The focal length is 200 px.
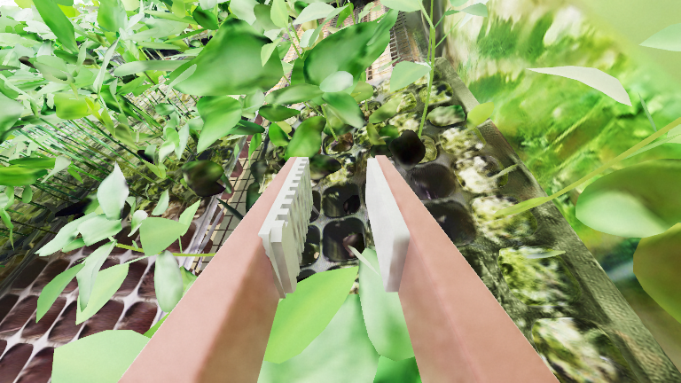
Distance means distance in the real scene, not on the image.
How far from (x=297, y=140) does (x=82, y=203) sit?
11.66 inches

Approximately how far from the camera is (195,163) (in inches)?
5.36

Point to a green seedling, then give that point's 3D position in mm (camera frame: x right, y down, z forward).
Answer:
(401, 70), at (34, -67, 109)

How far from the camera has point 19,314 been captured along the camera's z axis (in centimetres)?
23.4

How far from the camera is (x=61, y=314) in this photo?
212mm

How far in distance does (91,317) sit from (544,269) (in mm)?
401

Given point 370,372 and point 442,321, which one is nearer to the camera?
point 442,321

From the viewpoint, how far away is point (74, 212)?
0.762 feet

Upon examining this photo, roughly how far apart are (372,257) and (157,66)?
27.5cm

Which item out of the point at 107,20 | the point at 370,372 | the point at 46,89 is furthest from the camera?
the point at 107,20

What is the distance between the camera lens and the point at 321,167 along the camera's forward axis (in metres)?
0.185

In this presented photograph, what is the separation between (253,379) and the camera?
0.032 meters

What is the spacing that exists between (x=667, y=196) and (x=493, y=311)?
11.3cm

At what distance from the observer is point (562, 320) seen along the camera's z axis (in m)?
0.115

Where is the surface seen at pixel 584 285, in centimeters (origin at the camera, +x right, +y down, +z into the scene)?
(14.6, 5.6, 11.8)

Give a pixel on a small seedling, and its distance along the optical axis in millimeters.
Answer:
[156, 227], 104 millimeters

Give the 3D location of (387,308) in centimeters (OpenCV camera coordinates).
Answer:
(1.6, 3.9, 6.5)

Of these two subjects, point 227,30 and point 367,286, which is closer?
point 367,286

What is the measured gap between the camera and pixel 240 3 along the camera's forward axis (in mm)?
192
